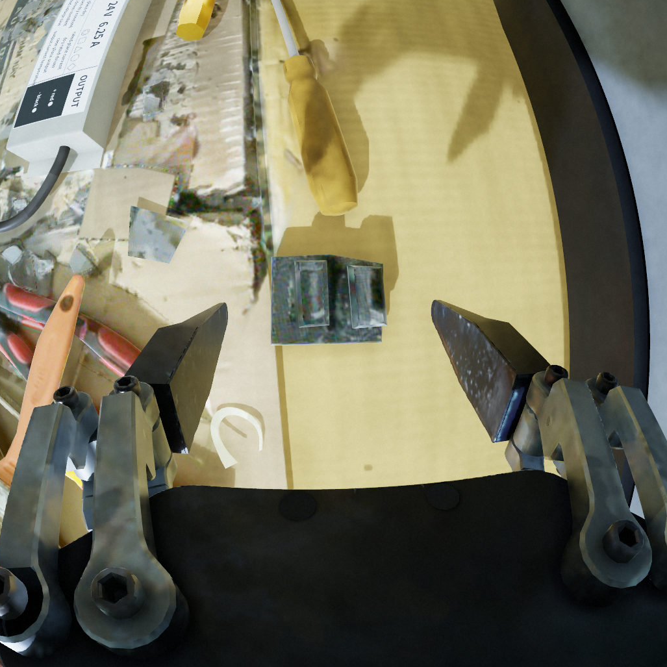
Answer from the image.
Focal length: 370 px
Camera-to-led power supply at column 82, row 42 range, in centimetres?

13.4cm.

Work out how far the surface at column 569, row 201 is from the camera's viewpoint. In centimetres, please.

12.9cm.

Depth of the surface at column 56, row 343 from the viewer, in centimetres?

14.6cm.

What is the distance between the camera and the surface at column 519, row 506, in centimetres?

4.2cm.

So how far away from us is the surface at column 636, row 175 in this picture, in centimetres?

9.1cm.

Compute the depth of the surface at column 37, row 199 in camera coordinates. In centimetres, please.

15.0cm.

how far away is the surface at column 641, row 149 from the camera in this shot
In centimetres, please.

8.5cm.

